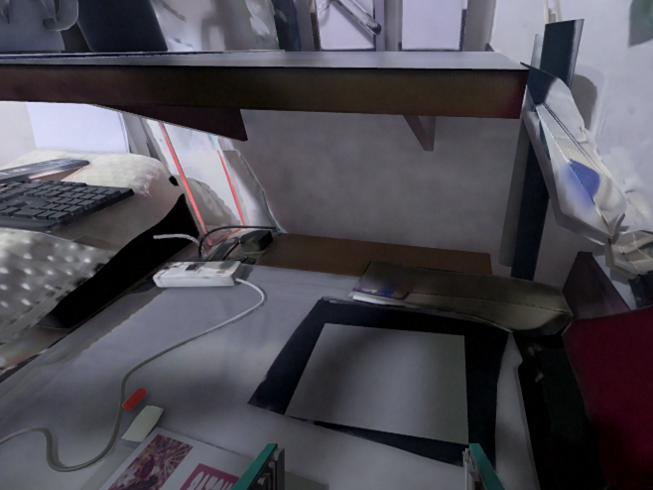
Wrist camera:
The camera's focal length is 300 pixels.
Q1. In terms of distance from the camera, does the white power strip @ (223, 273) exceed pixel (6, 35)? (Y/N)
A1. Y

Q2. Next, the distance between the white power strip @ (223, 273) and the black flat rectangle @ (477, 372). Give it in m. Reply in plain English.
A2. The Euclidean distance from the white power strip @ (223, 273) to the black flat rectangle @ (477, 372) measures 0.456 m.

Q3. I want the one farther from the camera, the black flat rectangle @ (477, 372) or pixel (451, 459). Reply in plain English.
A3. Looking at the black flat rectangle @ (477, 372) and pixel (451, 459), the one further back is the black flat rectangle @ (477, 372).

Q4. What distance separates pixel (646, 488) from the camera, in m? Reply in plain English.
A4. Pixel (646, 488) sits 0.187 m from the camera.

Q5. Which sits closer to the camera, pixel (347, 356) or pixel (470, 385), in this frame? Reply in plain English.
A5. In the depth comparison of pixel (347, 356) and pixel (470, 385), the closer one is pixel (470, 385).

Q6. what depth is pixel (139, 418) at
Give it in m. Reply in plain English.
A6. From where the picture was taken, pixel (139, 418) is about 0.394 m away.

Q7. What is the direct line distance between pixel (451, 459) and pixel (470, 385), in m? Reply in plain English.
A7. Measured in 3D, the distance from pixel (451, 459) to pixel (470, 385) is 0.094 m.

Q8. Report the depth value at pixel (124, 437). Give it in m. Reply in plain English.
A8. Measured from the camera, pixel (124, 437) is 0.382 m away.

